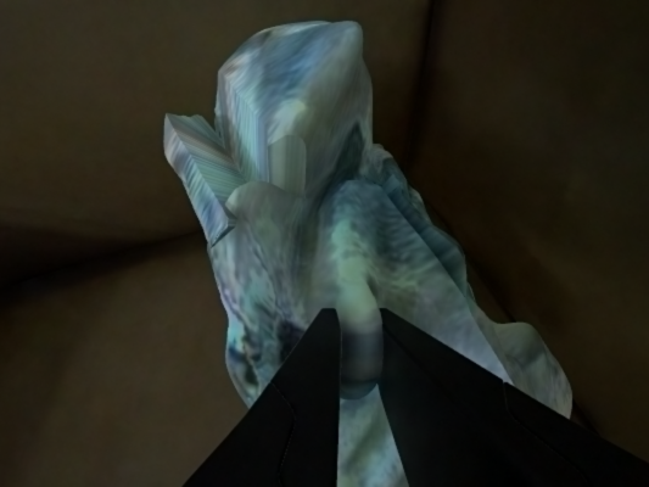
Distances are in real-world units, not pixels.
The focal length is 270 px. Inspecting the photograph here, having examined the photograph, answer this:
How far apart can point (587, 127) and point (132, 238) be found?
370 millimetres

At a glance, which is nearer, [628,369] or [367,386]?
[367,386]

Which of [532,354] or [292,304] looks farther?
[532,354]

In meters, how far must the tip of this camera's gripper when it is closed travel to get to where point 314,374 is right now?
0.035

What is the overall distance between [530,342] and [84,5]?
0.289 meters

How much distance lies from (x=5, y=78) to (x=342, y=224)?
0.231 metres

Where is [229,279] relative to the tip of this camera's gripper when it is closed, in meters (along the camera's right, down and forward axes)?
(-0.039, -0.011, 0.012)

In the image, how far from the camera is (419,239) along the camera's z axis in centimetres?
10.0

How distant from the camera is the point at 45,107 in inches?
6.59

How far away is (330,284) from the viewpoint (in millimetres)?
77

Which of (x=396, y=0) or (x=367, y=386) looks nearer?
(x=367, y=386)

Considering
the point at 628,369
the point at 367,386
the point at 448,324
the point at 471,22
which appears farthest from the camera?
the point at 471,22

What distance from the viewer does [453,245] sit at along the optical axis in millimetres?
101

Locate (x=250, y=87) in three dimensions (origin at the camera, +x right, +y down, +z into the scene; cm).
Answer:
(-2.5, -5.1, 8.6)

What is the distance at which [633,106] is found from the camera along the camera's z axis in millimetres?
118

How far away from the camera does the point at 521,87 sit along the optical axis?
0.163m

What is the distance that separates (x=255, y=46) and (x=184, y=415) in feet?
0.705

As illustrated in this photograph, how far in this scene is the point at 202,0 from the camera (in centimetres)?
15.4

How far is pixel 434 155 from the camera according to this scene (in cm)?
27.6

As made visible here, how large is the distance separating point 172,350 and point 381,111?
275 millimetres

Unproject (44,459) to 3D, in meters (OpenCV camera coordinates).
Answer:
(-0.186, 0.144, 0.166)

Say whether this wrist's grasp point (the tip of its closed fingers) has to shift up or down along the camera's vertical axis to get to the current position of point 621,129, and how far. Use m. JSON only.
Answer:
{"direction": "up", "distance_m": 0.073}

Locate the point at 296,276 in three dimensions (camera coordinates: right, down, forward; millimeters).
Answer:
(-11, 13, 99)

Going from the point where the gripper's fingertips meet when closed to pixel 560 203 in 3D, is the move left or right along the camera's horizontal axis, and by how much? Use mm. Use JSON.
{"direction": "right", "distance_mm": 129}

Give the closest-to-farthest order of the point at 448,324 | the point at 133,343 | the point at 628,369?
1. the point at 448,324
2. the point at 628,369
3. the point at 133,343

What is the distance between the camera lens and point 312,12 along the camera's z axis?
177 millimetres

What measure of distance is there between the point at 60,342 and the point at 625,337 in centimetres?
39.4
